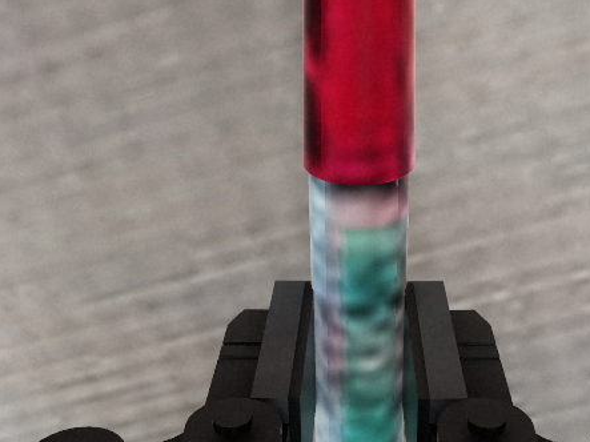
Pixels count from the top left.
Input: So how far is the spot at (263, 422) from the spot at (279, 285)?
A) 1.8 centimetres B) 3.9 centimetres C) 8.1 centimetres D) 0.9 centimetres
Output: B)
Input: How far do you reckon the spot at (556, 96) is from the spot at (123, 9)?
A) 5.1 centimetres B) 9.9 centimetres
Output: B)
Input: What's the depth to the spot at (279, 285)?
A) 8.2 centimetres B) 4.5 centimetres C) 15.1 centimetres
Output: C)
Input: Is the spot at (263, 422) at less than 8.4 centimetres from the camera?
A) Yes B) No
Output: B)
